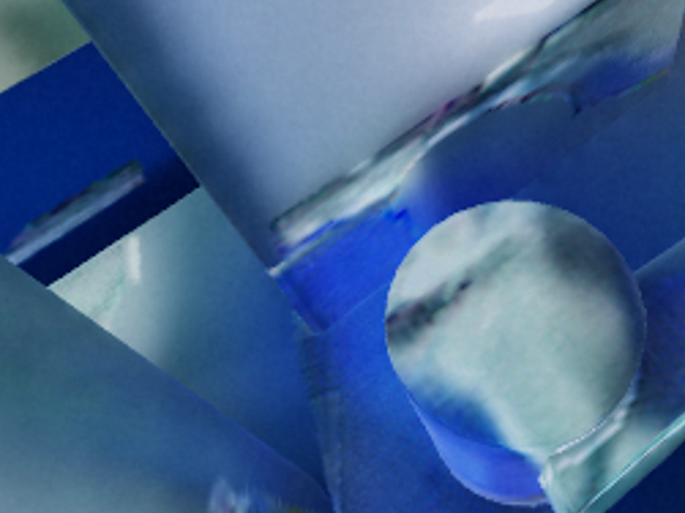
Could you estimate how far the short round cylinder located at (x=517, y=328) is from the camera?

Around 128 mm.

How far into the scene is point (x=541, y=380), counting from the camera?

Estimated at 123 mm.

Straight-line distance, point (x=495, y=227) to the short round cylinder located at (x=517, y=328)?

Best guess: 20 mm.

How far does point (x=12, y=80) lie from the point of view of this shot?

I'd estimate 575 mm.

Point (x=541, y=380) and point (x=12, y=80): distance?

They're about 539 mm apart.

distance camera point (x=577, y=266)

131 mm.

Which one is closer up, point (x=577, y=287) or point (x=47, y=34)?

I'd say point (x=577, y=287).

